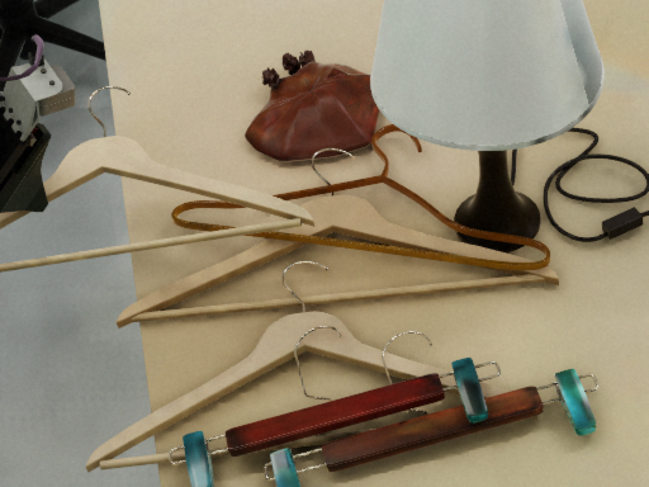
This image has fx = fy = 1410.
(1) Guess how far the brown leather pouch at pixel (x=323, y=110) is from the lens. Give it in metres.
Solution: It's roughly 1.60 meters from the lens.
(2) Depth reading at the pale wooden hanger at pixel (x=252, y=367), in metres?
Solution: 1.38 meters from the camera.
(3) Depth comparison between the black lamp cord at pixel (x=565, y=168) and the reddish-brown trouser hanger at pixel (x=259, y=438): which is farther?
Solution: That's the black lamp cord.
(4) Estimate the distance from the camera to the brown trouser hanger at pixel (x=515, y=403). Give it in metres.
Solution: That's 1.30 meters.
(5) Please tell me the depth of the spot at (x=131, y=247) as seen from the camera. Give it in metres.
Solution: Looks like 1.44 meters.
